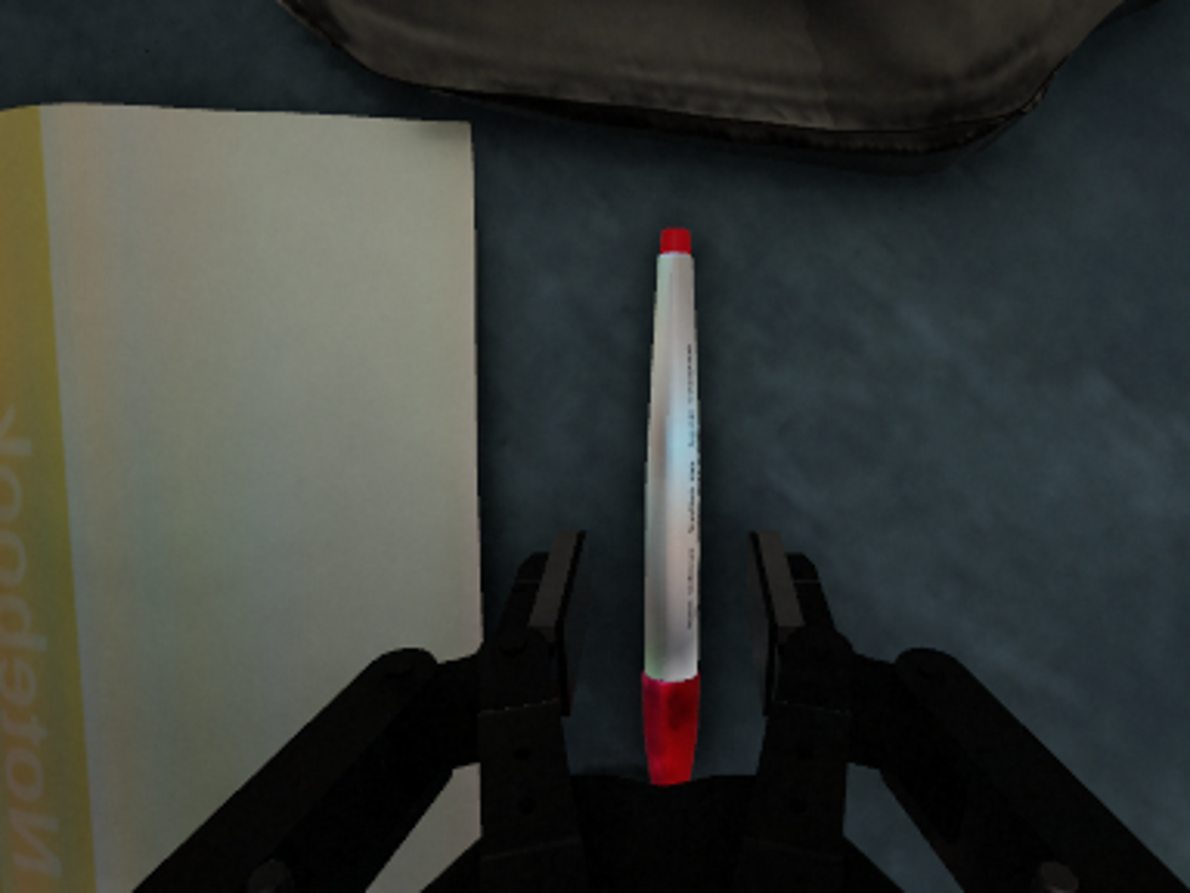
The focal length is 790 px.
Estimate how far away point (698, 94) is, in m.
0.178
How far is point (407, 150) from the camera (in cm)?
20.3
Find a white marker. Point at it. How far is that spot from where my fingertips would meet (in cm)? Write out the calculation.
Where the fingertips would meet: at (668, 579), depth ~ 18.0 cm
White marker: at (674, 488), depth ~ 19.7 cm
Ahead = object depth - fingertip depth = 19.7 - 18.0 = 1.7 cm
Right of the fingertips ~ 0.1 cm
Down from the fingertips ~ -2.0 cm
Straight-line distance = sqrt(ahead**2 + right**2 + down**2) = sqrt(1.7**2 + 0.1**2 + (-2.0)**2) = 2.6 cm
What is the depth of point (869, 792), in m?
0.218
